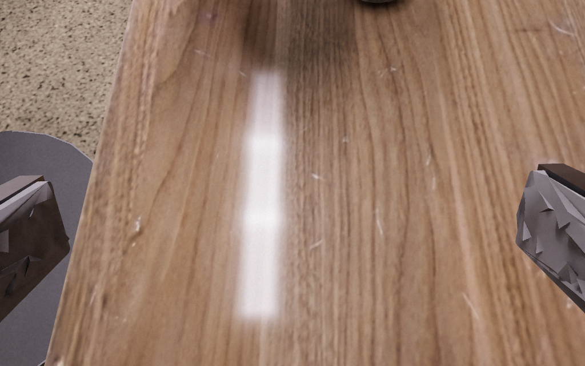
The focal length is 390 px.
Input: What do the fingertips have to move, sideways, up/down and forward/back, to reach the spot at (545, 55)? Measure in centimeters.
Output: Right by 16.7 cm / up by 1.3 cm / forward by 20.7 cm.
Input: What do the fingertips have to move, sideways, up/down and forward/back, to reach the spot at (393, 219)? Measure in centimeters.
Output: Right by 5.6 cm / down by 6.9 cm / forward by 12.9 cm.
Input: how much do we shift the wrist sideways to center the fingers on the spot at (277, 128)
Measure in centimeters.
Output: Left by 1.0 cm.
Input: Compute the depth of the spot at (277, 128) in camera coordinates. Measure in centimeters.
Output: Approximately 24.2 cm.
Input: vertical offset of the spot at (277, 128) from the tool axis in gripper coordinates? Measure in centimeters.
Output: Down by 2.9 cm.
